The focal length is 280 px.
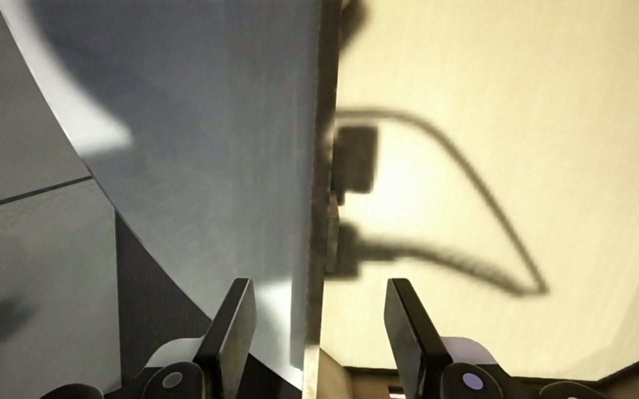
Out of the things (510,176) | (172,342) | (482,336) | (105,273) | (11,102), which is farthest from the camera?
(105,273)

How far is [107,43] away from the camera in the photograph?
0.161 meters

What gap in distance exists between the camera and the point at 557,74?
0.513 feet

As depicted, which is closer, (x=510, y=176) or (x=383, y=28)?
(x=383, y=28)

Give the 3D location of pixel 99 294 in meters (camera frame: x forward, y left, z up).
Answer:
(0.975, 0.776, -0.334)

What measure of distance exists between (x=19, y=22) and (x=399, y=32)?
217 millimetres

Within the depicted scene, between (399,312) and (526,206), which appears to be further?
(526,206)

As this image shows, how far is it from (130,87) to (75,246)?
0.931 meters

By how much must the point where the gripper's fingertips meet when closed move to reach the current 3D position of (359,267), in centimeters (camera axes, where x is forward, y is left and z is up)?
(8.6, -2.8, -1.0)

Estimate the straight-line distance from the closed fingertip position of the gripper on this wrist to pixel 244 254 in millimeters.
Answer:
106

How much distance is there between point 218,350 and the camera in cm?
7.1

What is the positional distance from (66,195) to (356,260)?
0.932 meters

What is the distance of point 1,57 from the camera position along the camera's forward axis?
56.2 cm

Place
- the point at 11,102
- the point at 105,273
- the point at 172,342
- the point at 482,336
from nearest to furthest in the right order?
the point at 172,342
the point at 482,336
the point at 11,102
the point at 105,273

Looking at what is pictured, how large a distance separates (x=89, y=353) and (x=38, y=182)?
668 millimetres

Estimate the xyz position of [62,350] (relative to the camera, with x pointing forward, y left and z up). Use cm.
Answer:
(85.3, 79.4, -46.6)

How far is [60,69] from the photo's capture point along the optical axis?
16.6 centimetres

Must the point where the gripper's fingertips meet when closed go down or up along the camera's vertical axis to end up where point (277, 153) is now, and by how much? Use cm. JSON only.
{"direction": "up", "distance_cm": 6.8}

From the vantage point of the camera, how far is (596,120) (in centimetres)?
16.3

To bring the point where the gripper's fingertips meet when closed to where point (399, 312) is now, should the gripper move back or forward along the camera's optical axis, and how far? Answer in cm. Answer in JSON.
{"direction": "back", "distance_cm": 2.2}

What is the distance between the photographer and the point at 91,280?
92.4 cm

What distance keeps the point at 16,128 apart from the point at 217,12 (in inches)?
30.22

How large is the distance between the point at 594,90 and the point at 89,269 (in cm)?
121.3

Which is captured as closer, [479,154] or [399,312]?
[399,312]

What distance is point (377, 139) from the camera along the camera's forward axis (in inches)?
6.66

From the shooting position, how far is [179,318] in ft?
3.681

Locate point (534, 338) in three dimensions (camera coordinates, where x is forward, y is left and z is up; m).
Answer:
(0.211, -0.165, -0.107)
